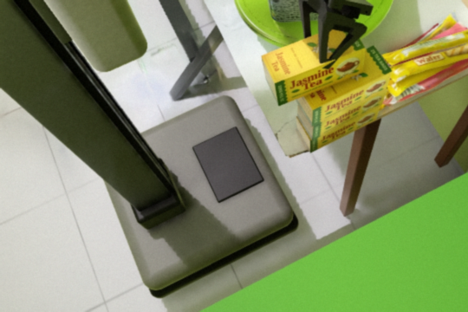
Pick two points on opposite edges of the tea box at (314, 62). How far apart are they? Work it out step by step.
Real span: about 7.9 cm
Edges: (305, 38), (324, 87)
Apparent span = sqrt((324 - 305)^2 + (87 - 38)^2) = 53 px
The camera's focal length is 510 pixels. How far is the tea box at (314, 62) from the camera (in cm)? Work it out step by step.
Distance from the camera = focal length * real span / apparent span = 510 * 7.9 / 53 = 76.0 cm
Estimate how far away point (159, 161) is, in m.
1.382
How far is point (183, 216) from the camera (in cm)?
148.8
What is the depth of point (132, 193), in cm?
129.1
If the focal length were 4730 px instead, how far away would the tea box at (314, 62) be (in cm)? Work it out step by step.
Distance from the camera = focal length * real span / apparent span = 4730 * 7.9 / 53 = 705.0 cm
